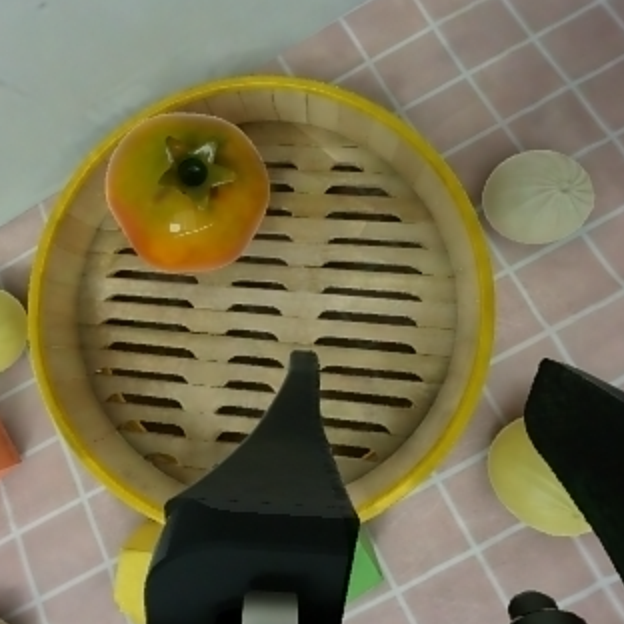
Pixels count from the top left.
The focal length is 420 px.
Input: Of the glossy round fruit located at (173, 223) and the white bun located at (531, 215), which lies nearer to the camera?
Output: The glossy round fruit
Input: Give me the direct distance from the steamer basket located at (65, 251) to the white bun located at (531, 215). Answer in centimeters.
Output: 24.6 cm
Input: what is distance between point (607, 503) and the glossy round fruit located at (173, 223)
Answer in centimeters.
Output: 15.3 cm
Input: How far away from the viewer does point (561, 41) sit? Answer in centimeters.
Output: 26.5 cm
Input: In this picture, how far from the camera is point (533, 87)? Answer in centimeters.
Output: 26.3 cm
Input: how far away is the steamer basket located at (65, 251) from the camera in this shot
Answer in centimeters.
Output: 20.7 cm
